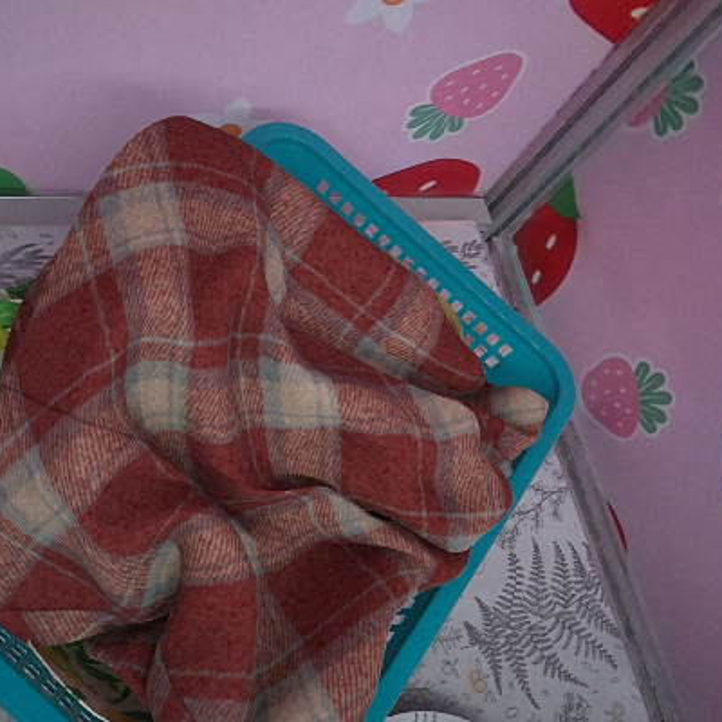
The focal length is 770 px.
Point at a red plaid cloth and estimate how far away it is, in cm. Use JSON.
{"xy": [300, 430], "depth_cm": 37.2}
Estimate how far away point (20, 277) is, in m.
0.51
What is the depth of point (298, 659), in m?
0.33
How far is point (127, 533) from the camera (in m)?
0.31
